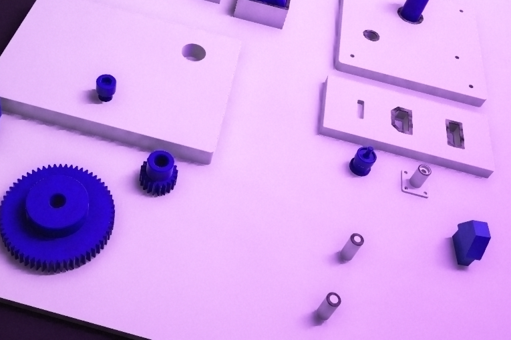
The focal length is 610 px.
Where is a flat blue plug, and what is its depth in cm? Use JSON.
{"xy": [467, 236], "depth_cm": 35.2}
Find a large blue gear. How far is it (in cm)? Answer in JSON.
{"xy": [67, 219], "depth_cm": 32.1}
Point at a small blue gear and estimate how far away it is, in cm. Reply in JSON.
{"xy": [162, 163], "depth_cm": 36.3}
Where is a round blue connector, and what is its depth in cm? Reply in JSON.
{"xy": [357, 167], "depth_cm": 39.1}
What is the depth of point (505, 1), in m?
0.549
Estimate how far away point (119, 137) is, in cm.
38.1
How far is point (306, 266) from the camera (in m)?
0.346
